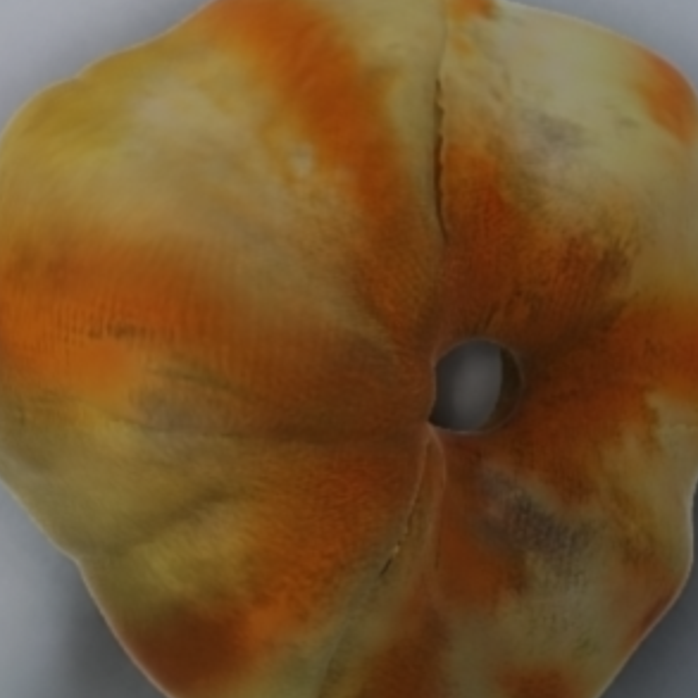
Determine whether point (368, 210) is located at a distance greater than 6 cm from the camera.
yes
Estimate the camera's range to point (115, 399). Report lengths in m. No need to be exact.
0.14 m
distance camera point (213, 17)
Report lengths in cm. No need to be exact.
16 cm
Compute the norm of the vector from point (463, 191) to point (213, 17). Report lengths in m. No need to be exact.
0.04 m
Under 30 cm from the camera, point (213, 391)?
yes
